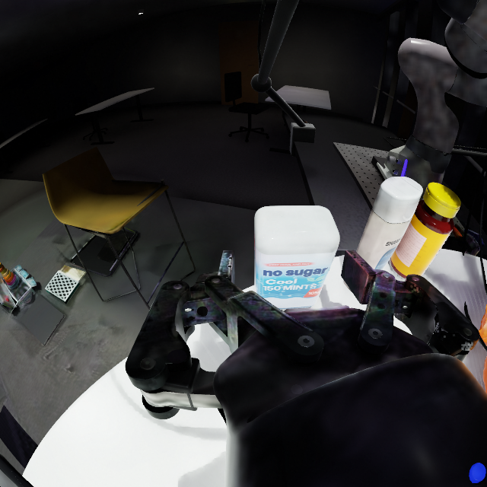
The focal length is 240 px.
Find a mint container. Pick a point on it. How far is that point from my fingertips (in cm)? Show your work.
Where the fingertips would meet: at (288, 258), depth ≈ 16.9 cm
Mint container: at (310, 251), depth ≈ 15.2 cm
Forward = object depth - fingertip depth = 15.2 - 16.9 = -1.7 cm
Right of the fingertips ≈ 1.2 cm
Down from the fingertips ≈ -0.5 cm
Straight-line distance = √(forward² + right² + down²) = √((-1.7)² + 1.2² + (-0.5)²) = 2.1 cm
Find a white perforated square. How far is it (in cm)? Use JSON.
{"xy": [58, 288], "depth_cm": 140.6}
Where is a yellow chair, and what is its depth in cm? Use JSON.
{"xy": [85, 205], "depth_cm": 96.1}
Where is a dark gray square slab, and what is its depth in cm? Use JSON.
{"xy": [37, 322], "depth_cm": 120.2}
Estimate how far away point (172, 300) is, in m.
0.097
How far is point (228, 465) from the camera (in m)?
0.037
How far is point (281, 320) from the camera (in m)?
0.079
